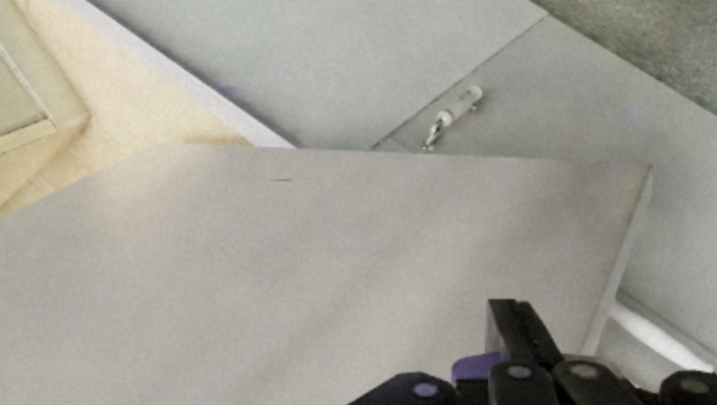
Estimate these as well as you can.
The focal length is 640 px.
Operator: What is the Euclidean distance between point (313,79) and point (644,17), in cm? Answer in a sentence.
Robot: The Euclidean distance from point (313,79) to point (644,17) measures 75.8cm.
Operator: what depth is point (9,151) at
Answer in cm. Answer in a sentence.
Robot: The camera is separated from point (9,151) by 56.6cm.
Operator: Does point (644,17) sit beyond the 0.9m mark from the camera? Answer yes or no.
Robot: Yes
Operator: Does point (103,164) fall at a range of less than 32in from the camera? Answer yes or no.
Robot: Yes
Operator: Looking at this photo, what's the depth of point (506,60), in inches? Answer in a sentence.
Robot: From the viewpoint of this photo, point (506,60) is 36.0in away.
